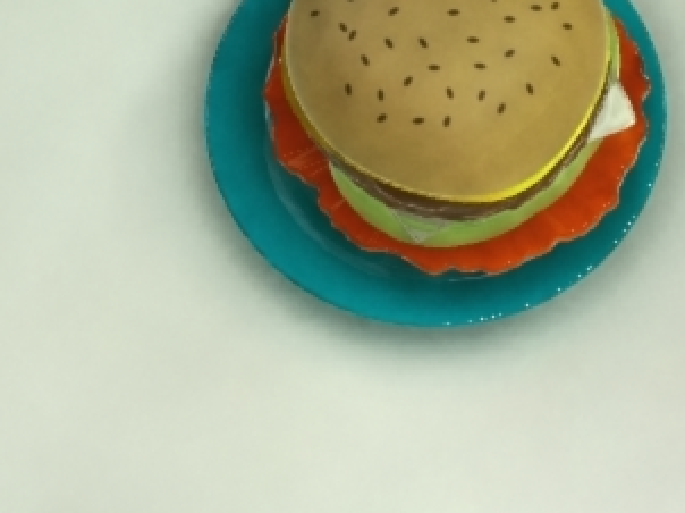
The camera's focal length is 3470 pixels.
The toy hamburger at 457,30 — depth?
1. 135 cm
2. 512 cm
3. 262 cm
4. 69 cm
4
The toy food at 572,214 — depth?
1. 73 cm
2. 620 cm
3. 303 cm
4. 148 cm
1
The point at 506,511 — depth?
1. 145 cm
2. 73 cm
2
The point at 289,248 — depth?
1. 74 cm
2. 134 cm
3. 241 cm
1
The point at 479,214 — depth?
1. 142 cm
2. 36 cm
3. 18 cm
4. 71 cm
4
